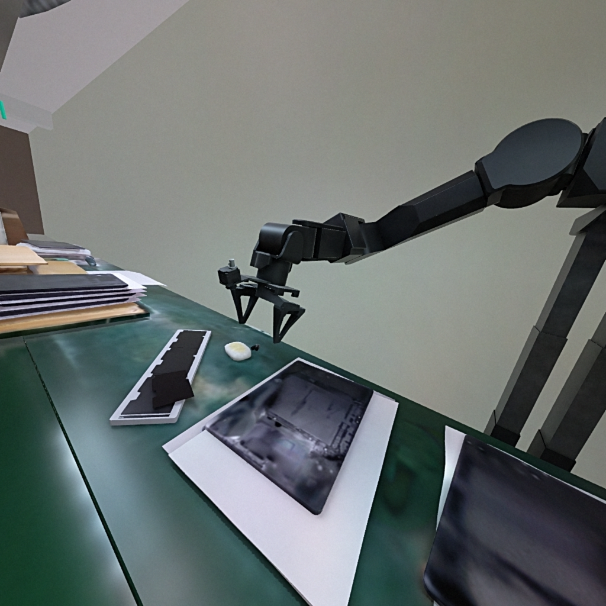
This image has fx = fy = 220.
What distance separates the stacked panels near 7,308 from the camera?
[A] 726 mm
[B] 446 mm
[B]
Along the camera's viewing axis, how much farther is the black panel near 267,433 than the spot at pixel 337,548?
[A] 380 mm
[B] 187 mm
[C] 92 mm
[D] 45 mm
[C]
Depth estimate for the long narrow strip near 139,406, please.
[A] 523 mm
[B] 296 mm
[B]
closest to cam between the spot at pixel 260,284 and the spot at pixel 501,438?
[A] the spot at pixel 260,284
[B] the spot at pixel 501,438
[A]
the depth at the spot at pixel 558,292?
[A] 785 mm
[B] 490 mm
[B]
